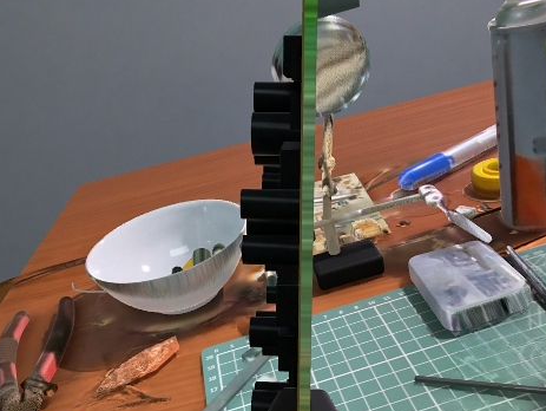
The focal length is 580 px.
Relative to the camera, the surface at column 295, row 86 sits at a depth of 0.13 metres.
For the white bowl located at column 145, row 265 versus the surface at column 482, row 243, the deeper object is the white bowl located at column 145, row 265.
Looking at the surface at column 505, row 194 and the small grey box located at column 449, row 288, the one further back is the surface at column 505, row 194.
